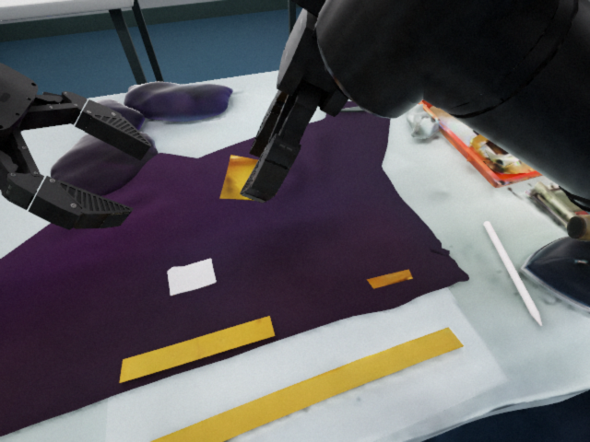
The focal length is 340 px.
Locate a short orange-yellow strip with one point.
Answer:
[396,277]

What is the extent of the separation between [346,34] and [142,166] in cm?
50.0

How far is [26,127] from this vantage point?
0.33 metres

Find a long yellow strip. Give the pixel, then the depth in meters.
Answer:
(421, 352), 0.370 meters

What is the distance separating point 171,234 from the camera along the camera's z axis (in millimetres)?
485

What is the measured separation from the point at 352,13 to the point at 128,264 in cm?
41.8

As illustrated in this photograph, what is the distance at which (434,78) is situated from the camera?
0.16 meters

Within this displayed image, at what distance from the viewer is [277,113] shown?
36.7 centimetres

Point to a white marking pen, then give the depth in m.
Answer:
[498, 246], 0.458 m

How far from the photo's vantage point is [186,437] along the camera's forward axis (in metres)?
0.32

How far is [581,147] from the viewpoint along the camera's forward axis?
180mm

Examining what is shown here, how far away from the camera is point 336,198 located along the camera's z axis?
0.53m

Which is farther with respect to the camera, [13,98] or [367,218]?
[367,218]

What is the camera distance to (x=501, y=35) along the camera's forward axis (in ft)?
0.47

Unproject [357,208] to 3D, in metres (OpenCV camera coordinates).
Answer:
(0.094, -0.019, 0.512)

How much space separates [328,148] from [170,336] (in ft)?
1.29

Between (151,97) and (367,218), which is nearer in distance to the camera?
(367,218)

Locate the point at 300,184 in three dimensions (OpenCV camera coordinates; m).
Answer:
(0.008, -0.058, 0.539)

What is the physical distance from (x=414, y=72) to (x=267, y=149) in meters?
0.17

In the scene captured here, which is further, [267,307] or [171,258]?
[171,258]
